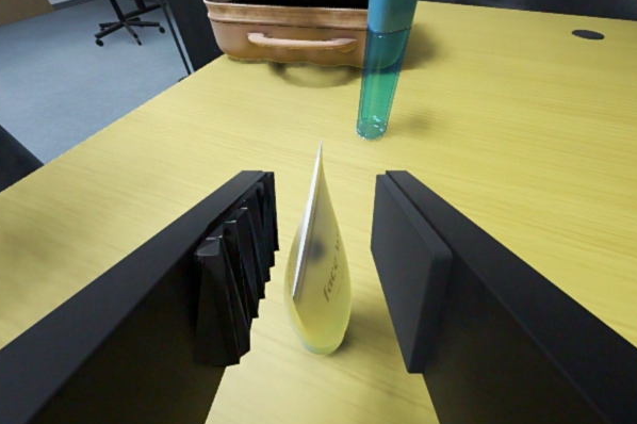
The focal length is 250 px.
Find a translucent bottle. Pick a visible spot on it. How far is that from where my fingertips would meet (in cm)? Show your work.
Where the fingertips would meet: at (324, 213), depth ≈ 8.3 cm
Translucent bottle: at (374, 83), depth ≈ 24.1 cm
Forward = object depth - fingertip depth = 24.1 - 8.3 = 15.8 cm
Right of the fingertips ≈ 4.7 cm
Down from the fingertips ≈ -12.6 cm
Straight-line distance = √(forward² + right² + down²) = √(15.8² + 4.7² + (-12.6)²) = 20.7 cm
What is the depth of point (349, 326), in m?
0.166
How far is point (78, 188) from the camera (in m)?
0.243
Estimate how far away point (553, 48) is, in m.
0.469
